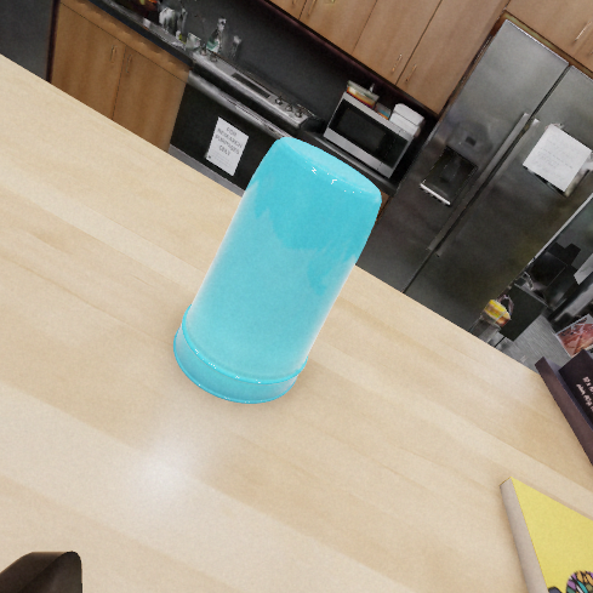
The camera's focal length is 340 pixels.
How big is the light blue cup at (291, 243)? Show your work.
Real size ≈ 12.7 cm
Endpoints: (216, 396), (335, 157)
Size in the image = √((335 - 216)² + (396 - 157)²) = 267 px
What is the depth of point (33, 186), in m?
0.227
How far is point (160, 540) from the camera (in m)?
0.117
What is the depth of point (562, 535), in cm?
20.1
